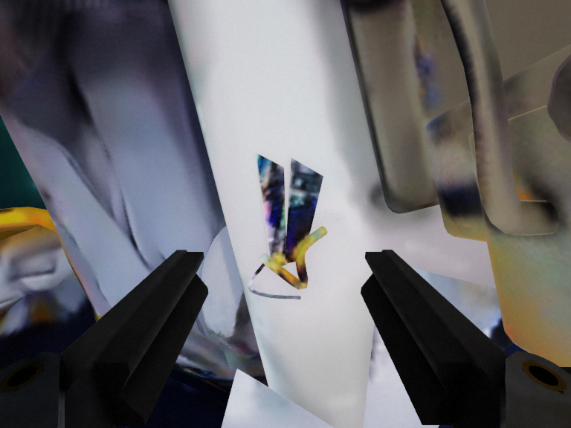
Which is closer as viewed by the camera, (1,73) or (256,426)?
(256,426)

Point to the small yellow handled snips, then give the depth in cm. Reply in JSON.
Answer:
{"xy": [284, 247], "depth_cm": 17.3}

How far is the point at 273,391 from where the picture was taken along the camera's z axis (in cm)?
17.8

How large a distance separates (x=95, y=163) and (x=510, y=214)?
1.185ft

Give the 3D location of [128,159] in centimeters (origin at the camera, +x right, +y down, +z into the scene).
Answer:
(-17.0, -5.9, 26.1)

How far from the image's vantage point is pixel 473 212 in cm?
14.8

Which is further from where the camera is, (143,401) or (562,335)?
(562,335)

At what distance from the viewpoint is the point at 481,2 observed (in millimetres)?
94

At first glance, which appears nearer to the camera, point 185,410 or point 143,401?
point 143,401

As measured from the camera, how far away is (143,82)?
0.26 m

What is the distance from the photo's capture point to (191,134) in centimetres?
26.0

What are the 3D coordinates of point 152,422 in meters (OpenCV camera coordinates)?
(-0.184, 0.289, 0.333)

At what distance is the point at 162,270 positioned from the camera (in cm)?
8.9

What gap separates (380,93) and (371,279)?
0.454 ft

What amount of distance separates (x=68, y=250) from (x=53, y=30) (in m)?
0.25

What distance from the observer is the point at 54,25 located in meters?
0.26

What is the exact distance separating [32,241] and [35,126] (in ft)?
0.69

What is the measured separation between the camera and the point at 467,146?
0.464 ft
